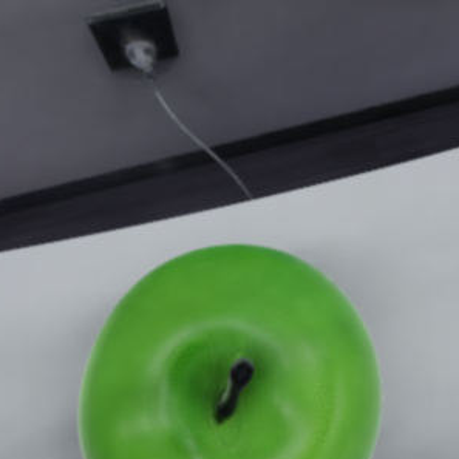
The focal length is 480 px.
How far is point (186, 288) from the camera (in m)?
0.108
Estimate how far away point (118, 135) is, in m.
0.726
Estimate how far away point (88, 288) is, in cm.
17.8
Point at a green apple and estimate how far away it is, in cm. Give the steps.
Position in the image: (197, 427)
Edge pixels: (79, 400), (383, 400)
Size in the image = 383 - 79 = 304 px
Actual size: about 7.0 cm
Depth = focal length * actual size / size in the image = 480 * 7.0 / 304 = 11.1 cm
